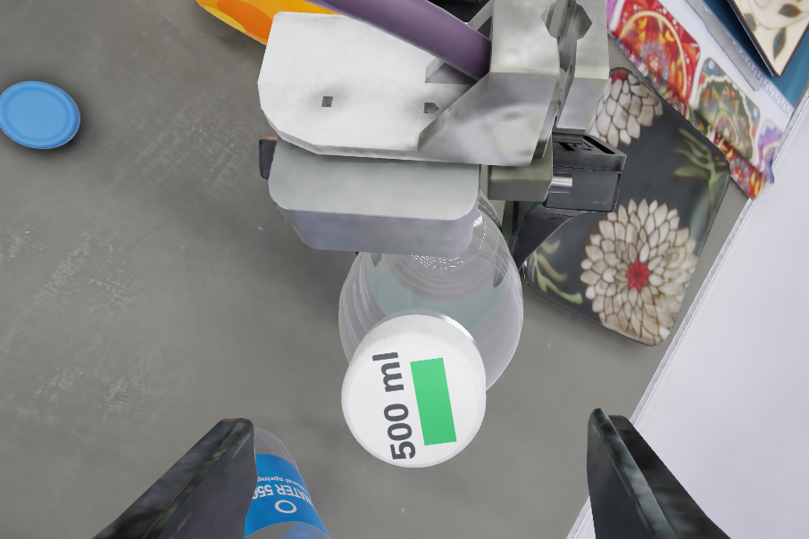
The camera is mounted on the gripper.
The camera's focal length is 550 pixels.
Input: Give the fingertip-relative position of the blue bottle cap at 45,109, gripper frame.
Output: left by 0.19 meters, up by 0.07 meters, forward by 0.19 meters
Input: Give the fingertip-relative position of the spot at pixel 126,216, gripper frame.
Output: left by 0.17 meters, up by 0.01 meters, forward by 0.21 meters
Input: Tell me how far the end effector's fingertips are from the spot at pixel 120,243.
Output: approximately 0.28 meters
